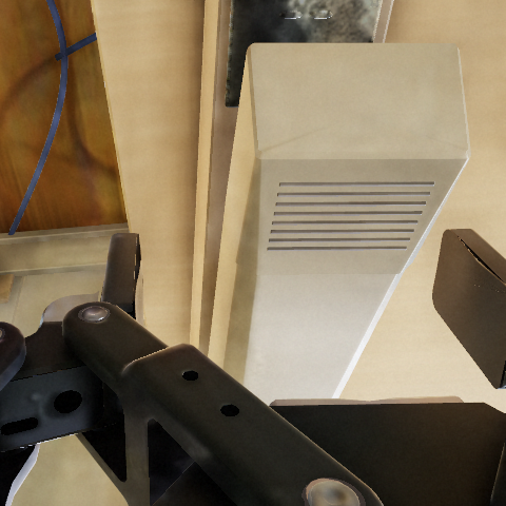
Query: What left-right and up-down translation of the end effector aligns it with the surface at 474,218, leaving depth alone? (Unit: centimeters) Digits only. Use signs: + is left and up.
Result: -5.4, +0.5
Query: Are the gripper and the surface at 429,347 aligned to within 4 centimeters? (yes/no)
Result: No
Query: how far r the fingers from the surface at 181,187
(Unit: centimeters) Digits only.
Result: 3.2
